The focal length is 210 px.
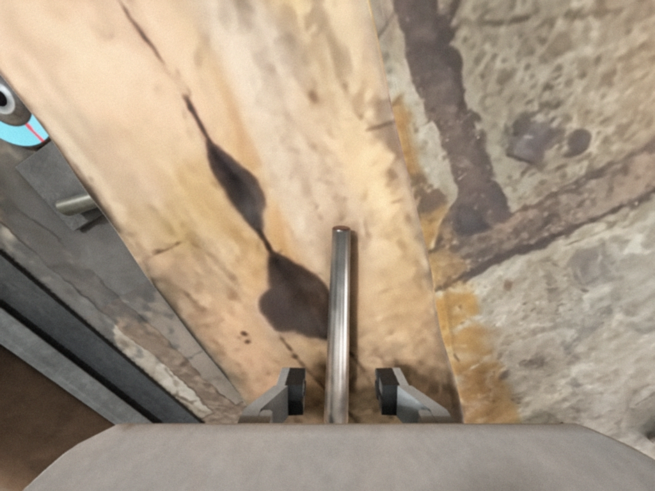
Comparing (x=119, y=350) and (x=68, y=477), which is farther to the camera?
(x=119, y=350)

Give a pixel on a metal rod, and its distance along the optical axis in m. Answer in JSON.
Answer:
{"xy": [341, 349], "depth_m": 0.140}

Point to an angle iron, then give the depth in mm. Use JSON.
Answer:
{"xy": [55, 364], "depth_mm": 319}

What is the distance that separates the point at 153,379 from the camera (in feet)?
1.185

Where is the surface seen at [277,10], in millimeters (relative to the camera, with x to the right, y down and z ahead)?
(-22, -105, 96)

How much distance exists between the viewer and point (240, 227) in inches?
5.08

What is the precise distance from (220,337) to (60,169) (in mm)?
280

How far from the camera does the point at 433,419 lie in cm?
9.4

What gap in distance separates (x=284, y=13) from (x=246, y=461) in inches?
6.95

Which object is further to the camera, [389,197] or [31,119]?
[31,119]

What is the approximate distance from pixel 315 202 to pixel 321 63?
6.5cm

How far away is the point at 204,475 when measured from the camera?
66 mm

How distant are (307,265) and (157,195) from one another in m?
0.094

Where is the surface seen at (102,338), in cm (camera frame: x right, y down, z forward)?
(-34.2, 14.2, 32.7)

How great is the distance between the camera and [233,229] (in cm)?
12.9

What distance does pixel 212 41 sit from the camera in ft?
0.327

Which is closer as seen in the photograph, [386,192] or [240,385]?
[386,192]

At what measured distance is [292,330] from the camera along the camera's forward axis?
15.6cm

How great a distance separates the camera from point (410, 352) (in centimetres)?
15.8
